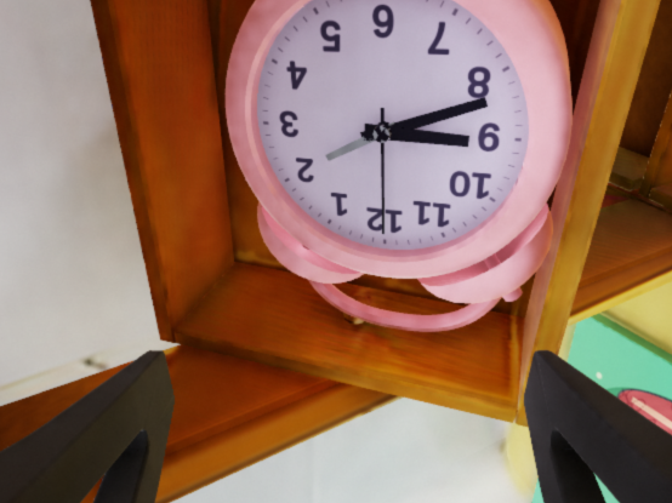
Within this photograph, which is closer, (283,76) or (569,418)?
(569,418)

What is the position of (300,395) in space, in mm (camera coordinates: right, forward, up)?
(-12, 184, -47)

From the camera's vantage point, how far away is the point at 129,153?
0.544ft

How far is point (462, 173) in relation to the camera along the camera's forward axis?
0.145 metres

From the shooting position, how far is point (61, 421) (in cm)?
8.1

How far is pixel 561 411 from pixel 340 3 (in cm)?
10.1

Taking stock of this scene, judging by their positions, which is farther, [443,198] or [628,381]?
[628,381]

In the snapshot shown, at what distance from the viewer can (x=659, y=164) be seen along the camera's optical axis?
0.968 feet

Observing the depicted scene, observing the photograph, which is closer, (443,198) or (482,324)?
(443,198)

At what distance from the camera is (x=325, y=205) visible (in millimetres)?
164

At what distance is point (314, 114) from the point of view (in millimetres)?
150

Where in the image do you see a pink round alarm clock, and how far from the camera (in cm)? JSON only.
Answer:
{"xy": [394, 96], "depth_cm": 14.1}

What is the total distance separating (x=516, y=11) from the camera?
0.119 metres

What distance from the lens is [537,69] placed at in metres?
0.122

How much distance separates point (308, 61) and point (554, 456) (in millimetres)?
106

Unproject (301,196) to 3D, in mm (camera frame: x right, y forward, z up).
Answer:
(-10, 165, 16)

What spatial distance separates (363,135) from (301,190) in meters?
0.027

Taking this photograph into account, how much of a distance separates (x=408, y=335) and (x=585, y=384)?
11.0 centimetres
